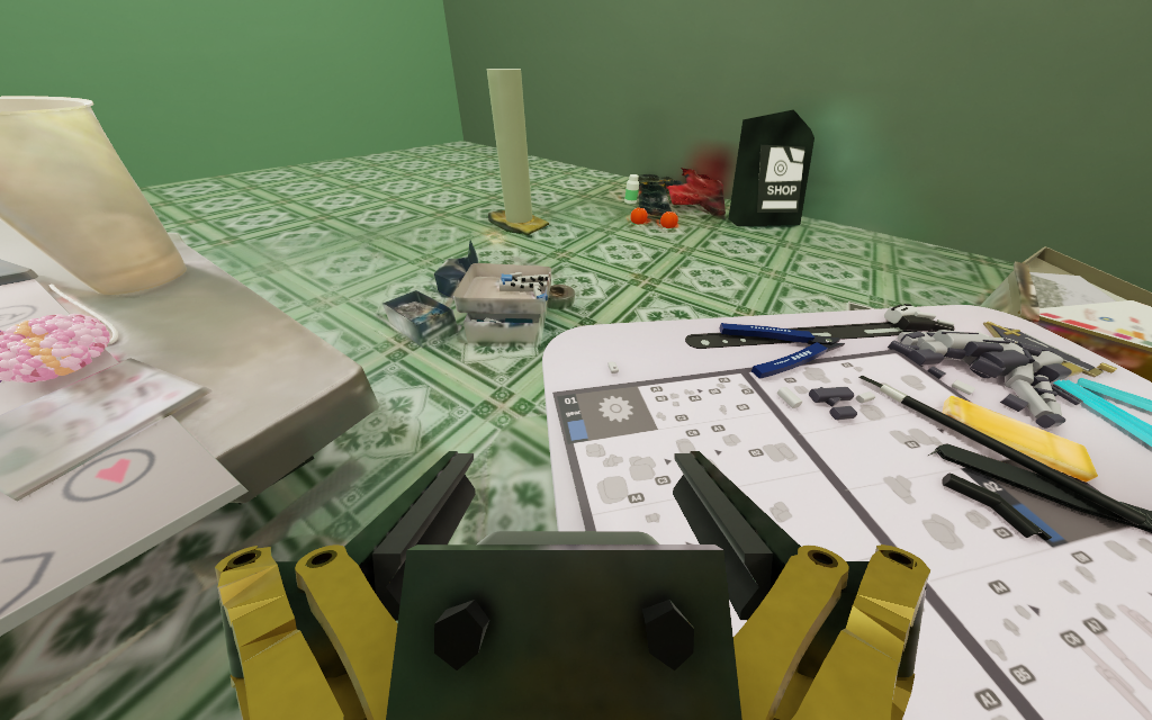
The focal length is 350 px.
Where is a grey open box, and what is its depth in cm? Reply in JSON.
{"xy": [479, 286], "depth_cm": 85.5}
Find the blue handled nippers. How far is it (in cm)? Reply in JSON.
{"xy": [765, 370], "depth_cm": 32.4}
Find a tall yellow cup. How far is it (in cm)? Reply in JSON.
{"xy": [89, 222], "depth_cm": 41.2}
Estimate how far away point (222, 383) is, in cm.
35.6
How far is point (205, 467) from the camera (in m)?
0.270
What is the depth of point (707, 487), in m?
0.128
